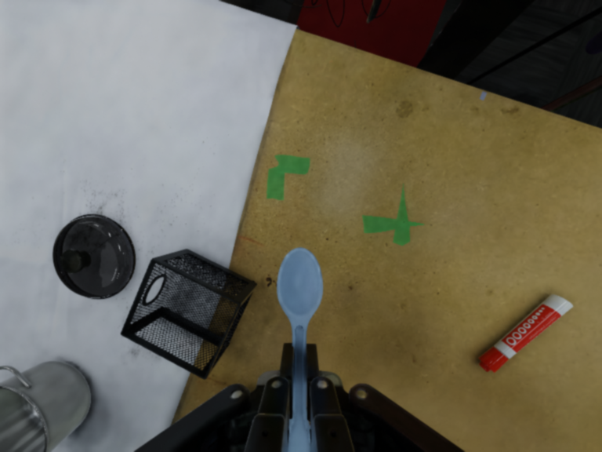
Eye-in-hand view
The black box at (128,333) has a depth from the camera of 9.1 inches.
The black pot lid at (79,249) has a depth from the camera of 10.8 inches.
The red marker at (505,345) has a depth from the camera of 9.5 inches.
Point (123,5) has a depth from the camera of 10.7 inches.
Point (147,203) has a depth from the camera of 11.2 inches.
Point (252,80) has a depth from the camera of 10.2 inches.
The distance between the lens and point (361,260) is 10.4 inches.
